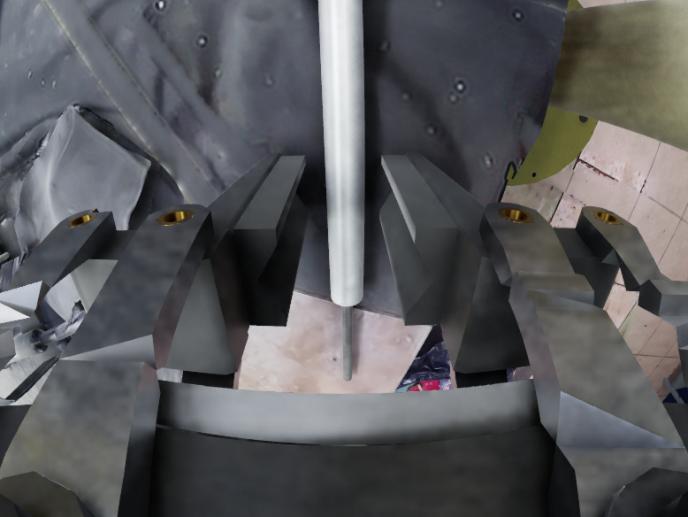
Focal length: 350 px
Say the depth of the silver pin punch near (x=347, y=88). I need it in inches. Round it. 3
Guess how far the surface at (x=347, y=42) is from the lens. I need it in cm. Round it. 8
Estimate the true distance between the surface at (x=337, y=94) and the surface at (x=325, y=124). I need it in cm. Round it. 1
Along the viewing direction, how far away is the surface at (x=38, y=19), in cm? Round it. 8
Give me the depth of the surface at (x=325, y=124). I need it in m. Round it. 0.09
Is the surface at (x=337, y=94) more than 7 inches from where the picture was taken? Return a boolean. False
